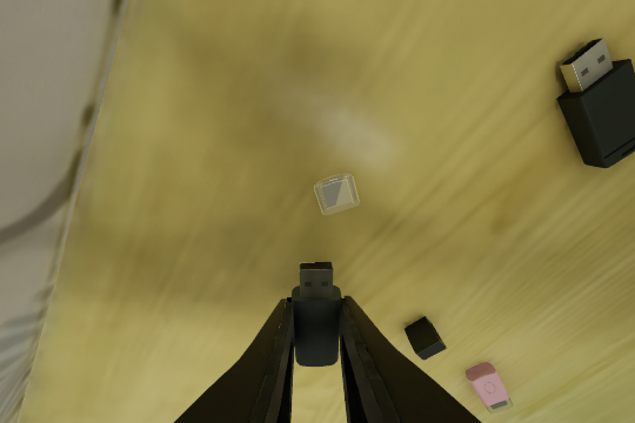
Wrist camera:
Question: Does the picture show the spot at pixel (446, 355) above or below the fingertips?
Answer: below

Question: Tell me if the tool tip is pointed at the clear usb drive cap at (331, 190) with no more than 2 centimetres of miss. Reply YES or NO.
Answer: NO

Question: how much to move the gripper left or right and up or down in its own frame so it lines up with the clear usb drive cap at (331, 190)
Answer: 0.7 centimetres to the right, then 4.2 centimetres up

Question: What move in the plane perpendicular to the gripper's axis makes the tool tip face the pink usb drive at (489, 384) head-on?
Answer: 12.7 centimetres to the right, then 10.7 centimetres down

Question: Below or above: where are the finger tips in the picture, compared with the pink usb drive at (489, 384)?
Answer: above

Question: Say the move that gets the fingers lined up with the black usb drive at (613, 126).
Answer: 12.1 centimetres to the right, then 6.9 centimetres up

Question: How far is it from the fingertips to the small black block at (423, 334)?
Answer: 8.5 centimetres

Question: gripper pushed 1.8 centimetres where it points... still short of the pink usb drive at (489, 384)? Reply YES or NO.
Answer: YES

